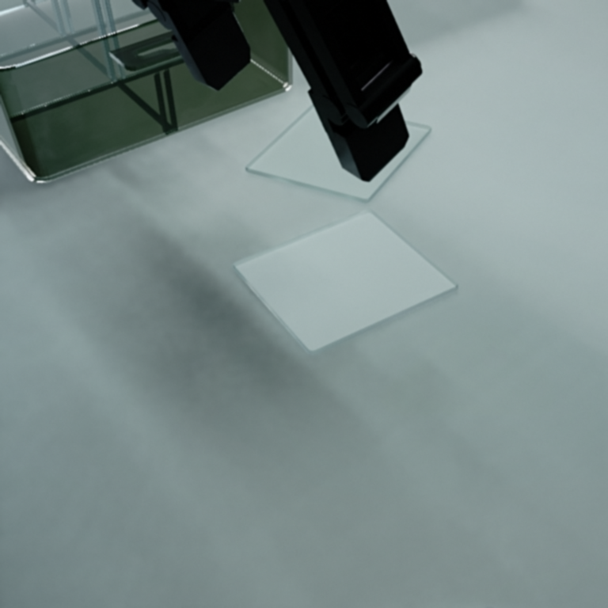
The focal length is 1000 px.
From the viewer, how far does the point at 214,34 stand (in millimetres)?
288

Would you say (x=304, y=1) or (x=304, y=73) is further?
(x=304, y=73)

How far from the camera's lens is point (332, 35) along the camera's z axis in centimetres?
21.1

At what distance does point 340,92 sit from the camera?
0.732 ft

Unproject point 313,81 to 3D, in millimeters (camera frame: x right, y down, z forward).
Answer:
(2, -51, 229)

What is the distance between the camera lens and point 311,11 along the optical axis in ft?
0.675

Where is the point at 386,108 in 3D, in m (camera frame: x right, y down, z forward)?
(0.019, -0.044, 0.227)

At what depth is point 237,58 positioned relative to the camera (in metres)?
0.298

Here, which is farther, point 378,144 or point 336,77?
point 378,144

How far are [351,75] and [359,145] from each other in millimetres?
29

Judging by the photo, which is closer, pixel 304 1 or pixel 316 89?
pixel 304 1

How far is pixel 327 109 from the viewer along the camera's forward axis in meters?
0.235

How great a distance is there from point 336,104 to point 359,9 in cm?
2.2

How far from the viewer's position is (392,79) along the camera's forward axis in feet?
0.737

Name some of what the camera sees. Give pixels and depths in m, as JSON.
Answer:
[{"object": "short clear divider", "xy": [366, 277], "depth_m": 0.299}]

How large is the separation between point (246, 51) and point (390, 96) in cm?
8.7

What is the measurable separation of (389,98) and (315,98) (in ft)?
0.065

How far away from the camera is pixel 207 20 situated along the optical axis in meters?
0.285
